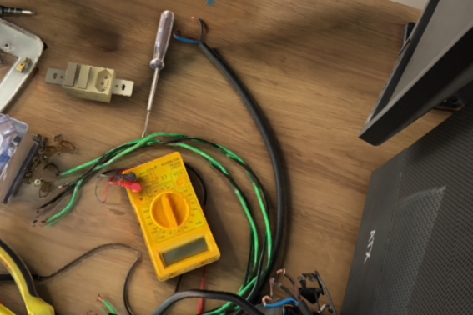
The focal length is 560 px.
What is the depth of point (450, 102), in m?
0.700
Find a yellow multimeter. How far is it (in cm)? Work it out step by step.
Position in the image: (177, 206)
Opposite edges: (149, 161), (190, 269)
Apparent size = sqrt((190 - 149)^2 + (269 - 161)^2) = 116 px
Physical size ≈ 12.8 cm
Depth = focal length * physical size / apparent size = 560 * 12.8 / 116 = 61.8 cm
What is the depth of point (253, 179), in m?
0.657
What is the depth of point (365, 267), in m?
0.563
